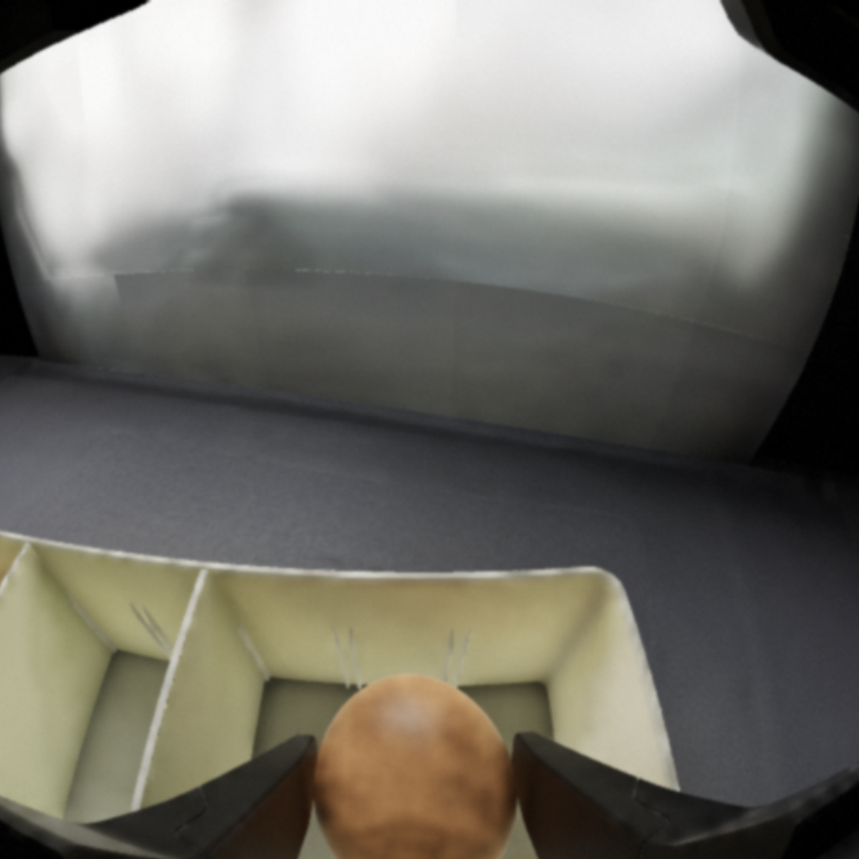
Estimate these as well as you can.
Prompt: Side offset from my fingertips to the divider at (32, 640) in inches? Digits only. Positive means left.
Response: 4.8

Prompt: I need the approach-axis distance from the fingertips to the divider at (32, 640). [inches] Digits only.
Response: 0.8

